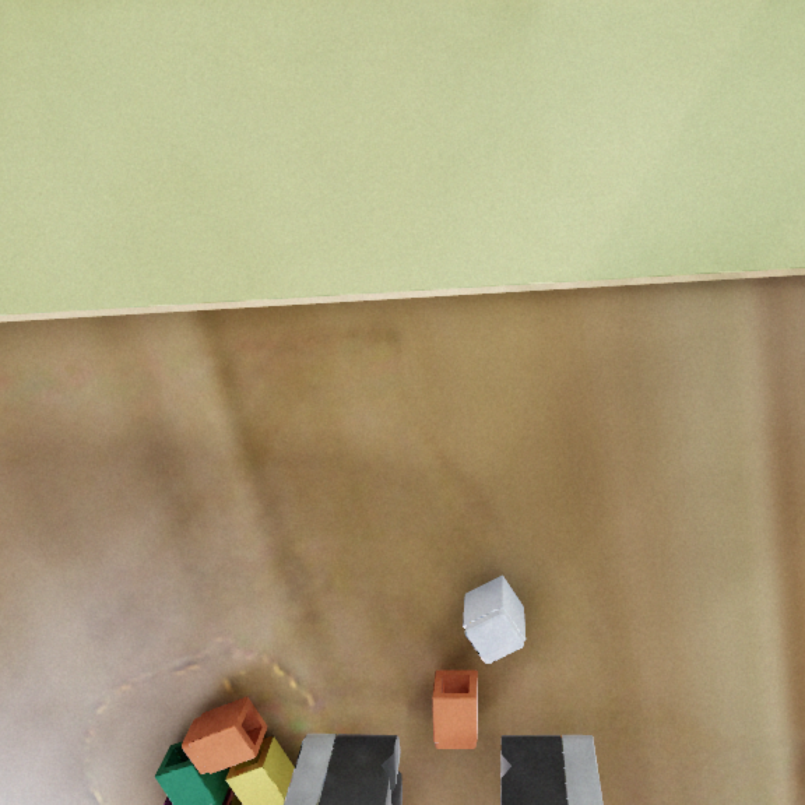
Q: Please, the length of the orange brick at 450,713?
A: 1.3 centimeters
